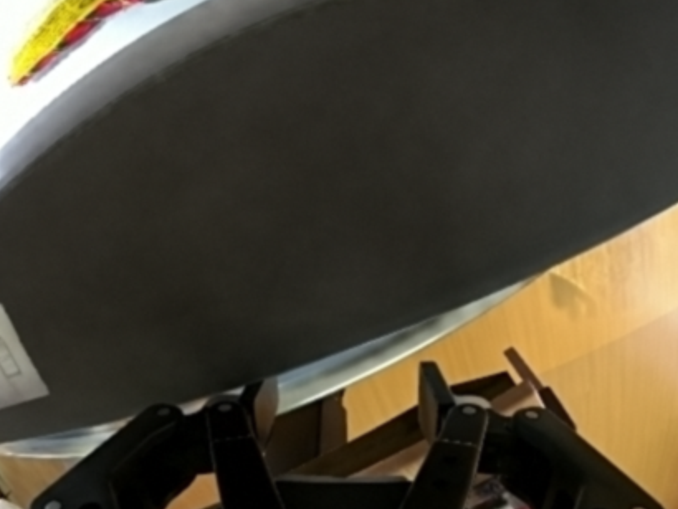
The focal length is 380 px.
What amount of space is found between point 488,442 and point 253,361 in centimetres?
7.8

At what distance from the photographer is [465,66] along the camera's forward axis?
0.095 metres

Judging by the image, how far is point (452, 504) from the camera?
0.059 m

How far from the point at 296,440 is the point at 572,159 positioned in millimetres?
443

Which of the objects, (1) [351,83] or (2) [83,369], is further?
(2) [83,369]

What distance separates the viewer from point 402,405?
1.084 meters

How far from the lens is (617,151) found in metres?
0.097

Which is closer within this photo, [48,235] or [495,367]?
[48,235]

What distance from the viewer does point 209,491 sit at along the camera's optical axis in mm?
1238

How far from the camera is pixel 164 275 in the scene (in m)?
0.114

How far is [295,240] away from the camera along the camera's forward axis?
4.31 inches

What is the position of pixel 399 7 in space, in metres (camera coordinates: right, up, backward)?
(0.016, 0.070, -0.091)

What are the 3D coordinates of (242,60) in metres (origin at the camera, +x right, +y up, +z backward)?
(-0.028, 0.055, -0.097)

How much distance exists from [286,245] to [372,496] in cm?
7.1

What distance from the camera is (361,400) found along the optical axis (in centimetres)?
108.5

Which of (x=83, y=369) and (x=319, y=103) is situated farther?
(x=83, y=369)

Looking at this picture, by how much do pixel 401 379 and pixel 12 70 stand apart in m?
1.093

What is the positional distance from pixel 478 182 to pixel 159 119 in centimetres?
9.5

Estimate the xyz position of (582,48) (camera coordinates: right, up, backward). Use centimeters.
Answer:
(7.4, 6.6, -9.0)

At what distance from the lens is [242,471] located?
71mm

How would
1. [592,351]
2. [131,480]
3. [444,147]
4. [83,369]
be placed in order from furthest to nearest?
1. [592,351]
2. [83,369]
3. [444,147]
4. [131,480]

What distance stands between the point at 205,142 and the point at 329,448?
0.409 meters

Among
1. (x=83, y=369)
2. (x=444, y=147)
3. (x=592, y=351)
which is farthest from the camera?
(x=592, y=351)
